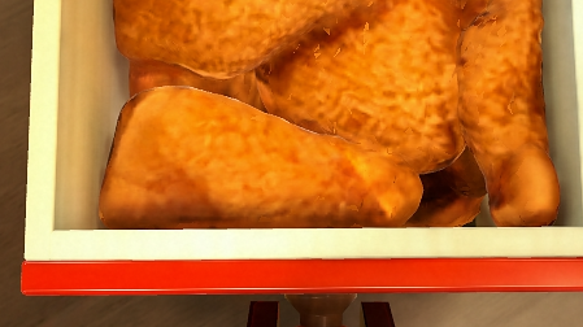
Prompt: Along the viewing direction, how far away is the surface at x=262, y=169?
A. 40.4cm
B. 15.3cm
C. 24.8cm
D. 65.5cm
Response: B. 15.3cm

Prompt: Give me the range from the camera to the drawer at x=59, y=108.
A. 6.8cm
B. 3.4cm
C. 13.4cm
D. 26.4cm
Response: C. 13.4cm

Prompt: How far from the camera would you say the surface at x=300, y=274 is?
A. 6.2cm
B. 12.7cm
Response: B. 12.7cm

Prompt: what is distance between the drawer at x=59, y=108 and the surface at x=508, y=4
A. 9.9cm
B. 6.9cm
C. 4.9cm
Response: A. 9.9cm

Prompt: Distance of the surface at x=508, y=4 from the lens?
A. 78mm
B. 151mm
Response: B. 151mm

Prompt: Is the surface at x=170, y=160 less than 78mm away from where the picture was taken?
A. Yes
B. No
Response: B. No

